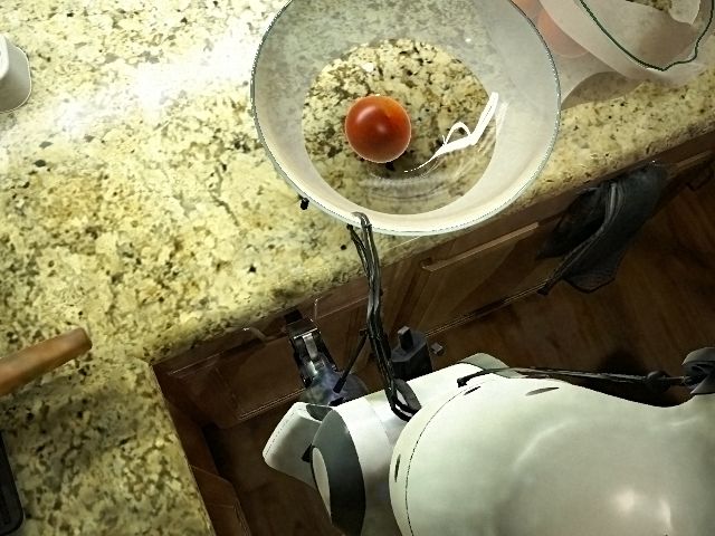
### Does the camera see the wooden rod at (29, 361) from a shorter distance than pixel (172, 172)? Answer in JSON.
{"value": true}

### I'm trying to tell which is farther from the camera, the grey towel at (618, 208) or pixel (322, 382). Answer in JSON.
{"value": "grey towel at (618, 208)"}

### Is the distance from the camera to pixel (507, 363) greater than the distance to the red tomato at (372, 127)? Answer in JSON.
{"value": true}

### Between pixel (387, 274) and pixel (705, 499), which is nearer the lens? Answer in JSON.
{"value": "pixel (705, 499)"}

### I'd like the distance from the camera to pixel (47, 417). In cm, please. Answer in JSON.
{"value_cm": 74.2}

### How far apart, point to point, are the wooden rod at (29, 361) and the red tomato at (372, 127), in cm? Answer in JSON.
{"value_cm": 38.4}

### I need the actual distance from the grey towel at (618, 208) to pixel (322, 382), not the on-screen one. In cm, please. Answer in JSON.
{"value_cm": 44.1}

